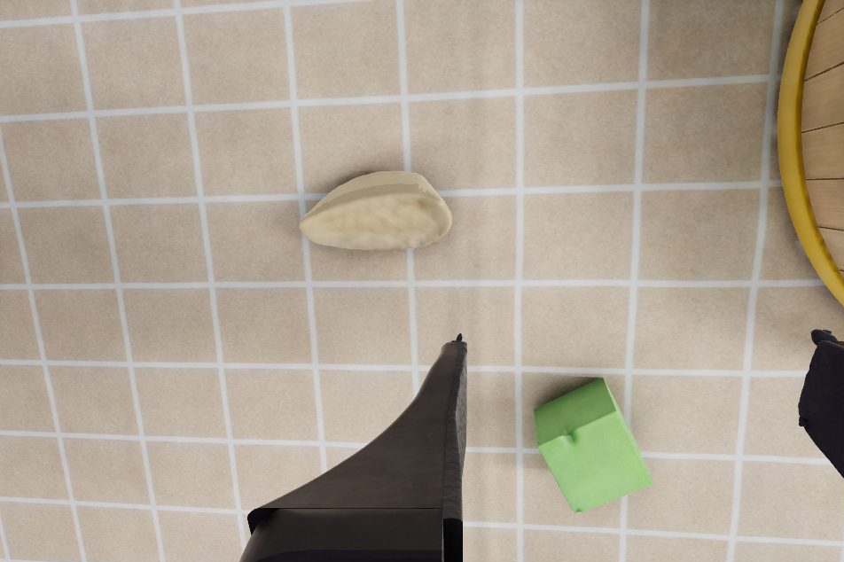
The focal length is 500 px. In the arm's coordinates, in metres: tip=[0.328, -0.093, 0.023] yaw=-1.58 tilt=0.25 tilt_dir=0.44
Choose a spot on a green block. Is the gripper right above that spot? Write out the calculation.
Green block: pixel (582, 471)
Where the gripper would land: (584, 289)
Offset right in the picture ≈ -0.002 m
Offset up in the picture ≈ -0.066 m
Picture right, in the arm's axes = (cos(yaw), sin(yaw)) = (cos(-1.58), sin(-1.58)) = (-0.009, -1.000)
Picture up, in the arm's axes = (-sin(yaw), cos(yaw)) = (1.000, -0.009)
Move = offset right × picture right + offset up × picture up = -0.002 × (-0.009, -1.000) + (-0.066) × (1.000, -0.009) = (-0.066, 0.003) m
Target = tip + move = (0.328, -0.093) + (-0.066, 0.003) = (0.262, -0.090) m
Length of the move = √((-0.066)² + 0.003²) = 0.066 m
Lined up (within 0.02 m)? 0.066 ≥ 0.02, so no
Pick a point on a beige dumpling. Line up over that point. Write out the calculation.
Beige dumpling: pixel (376, 211)
Where the gripper would land: (584, 289)
Offset right in the picture ≈ -0.082 m
Offset up in the picture ≈ 0.034 m
Picture right, in the arm's axes = (cos(yaw), sin(yaw)) = (cos(-1.58), sin(-1.58)) = (-0.009, -1.000)
Picture up, in the arm's axes = (-sin(yaw), cos(yaw)) = (1.000, -0.009)
Move = offset right × picture right + offset up × picture up = -0.082 × (-0.009, -1.000) + 0.034 × (1.000, -0.009) = (0.035, 0.082) m
Target = tip + move = (0.328, -0.093) + (0.035, 0.082) = (0.363, -0.011) m
Length of the move = √(0.035² + 0.082²) = 0.089 m
Already lined up (within 0.02 m)? 0.089 ≥ 0.02, so no
